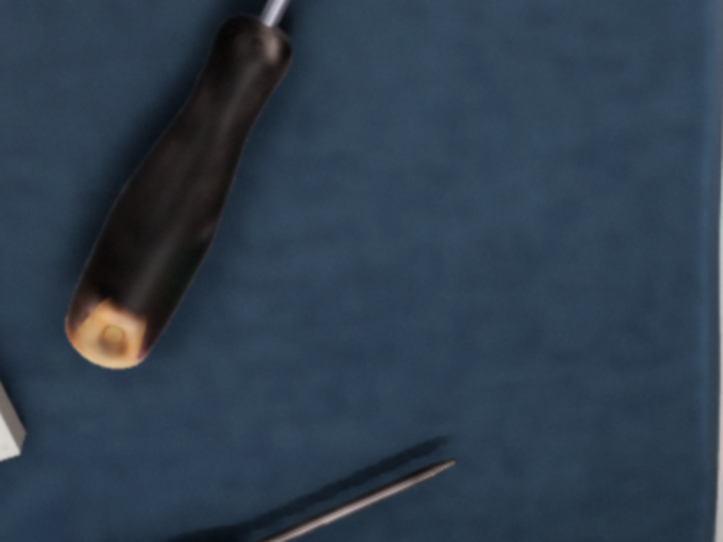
| the spot at pixel [581, 252] distance to camera | 41 centimeters |
| depth of the spot at pixel [146, 305] | 38 centimeters |
| dist the spot at pixel [695, 268] to the spot at pixel [581, 252] | 3 centimeters |
| the spot at pixel [695, 268] range from camera | 42 centimeters |
